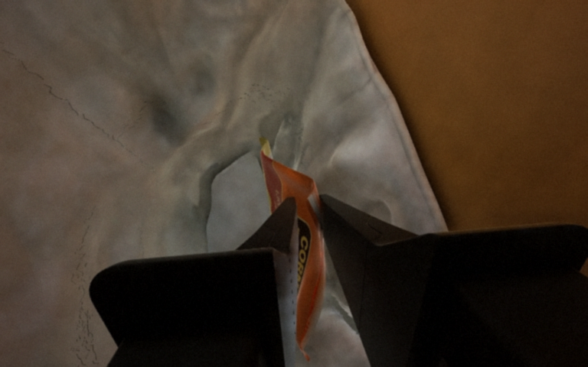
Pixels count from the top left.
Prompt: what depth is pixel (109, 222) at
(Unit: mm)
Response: 171

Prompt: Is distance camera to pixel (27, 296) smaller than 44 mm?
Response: no

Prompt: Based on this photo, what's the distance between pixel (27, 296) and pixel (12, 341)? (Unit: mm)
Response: 20

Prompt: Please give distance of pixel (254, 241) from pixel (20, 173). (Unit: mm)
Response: 133

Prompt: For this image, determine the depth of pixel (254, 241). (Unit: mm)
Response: 62

